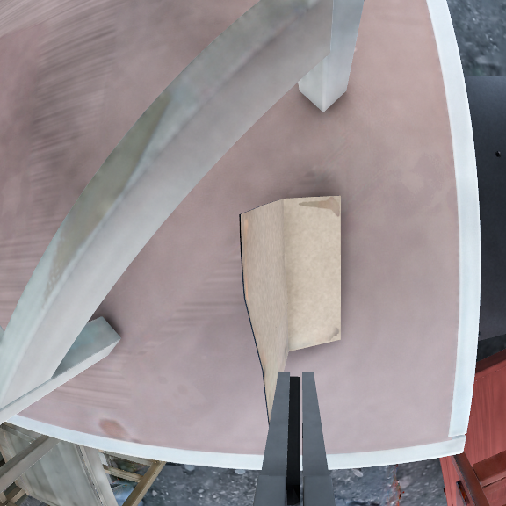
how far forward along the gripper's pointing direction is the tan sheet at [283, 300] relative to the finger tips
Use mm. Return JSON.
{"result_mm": 102}
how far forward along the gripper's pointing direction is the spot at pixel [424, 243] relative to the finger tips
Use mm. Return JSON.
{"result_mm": 143}
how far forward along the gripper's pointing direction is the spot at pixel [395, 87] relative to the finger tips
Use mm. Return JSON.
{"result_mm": 173}
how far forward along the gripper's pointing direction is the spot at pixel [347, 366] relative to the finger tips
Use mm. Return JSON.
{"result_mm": 123}
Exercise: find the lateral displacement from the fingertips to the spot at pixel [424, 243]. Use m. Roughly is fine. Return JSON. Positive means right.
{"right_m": 0.10}
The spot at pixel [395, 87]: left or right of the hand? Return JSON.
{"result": "right"}
